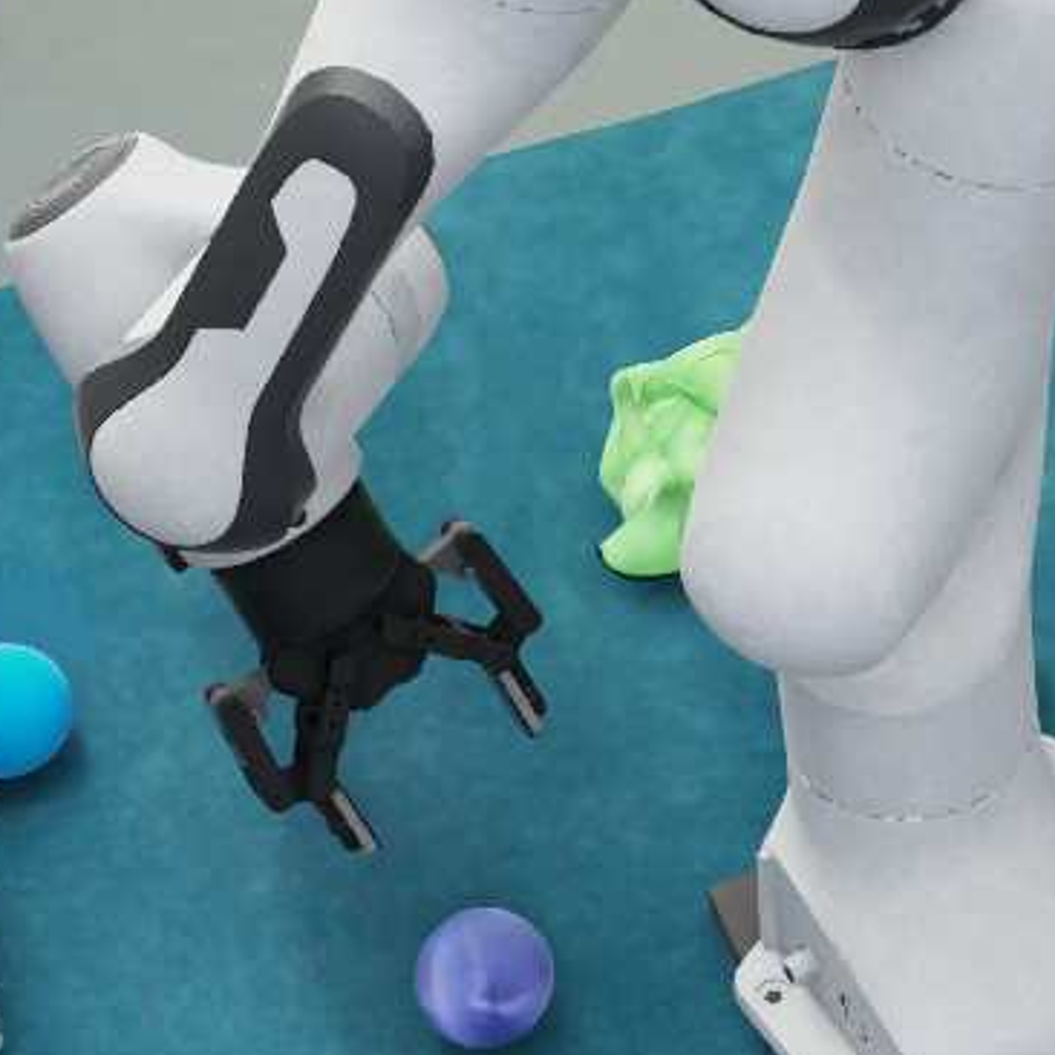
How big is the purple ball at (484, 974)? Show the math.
True size ≈ 6.0 cm
Edge pixels: (484, 907), (484, 1045)
Size in the image = 1045 − 907 = 138 px
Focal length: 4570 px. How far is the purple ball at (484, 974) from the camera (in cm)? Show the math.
Distance from the camera = focal length × true size ÷ size in the image = 4570 × 6.0 ÷ 138 = 198.7 cm
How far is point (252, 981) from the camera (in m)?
2.09
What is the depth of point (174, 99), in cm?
367.8
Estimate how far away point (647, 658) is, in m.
2.23
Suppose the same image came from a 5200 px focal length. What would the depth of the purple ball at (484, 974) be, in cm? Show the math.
Distance from the camera = focal length × true size ÷ size in the image = 5200 × 6.0 ÷ 138 = 226.1 cm
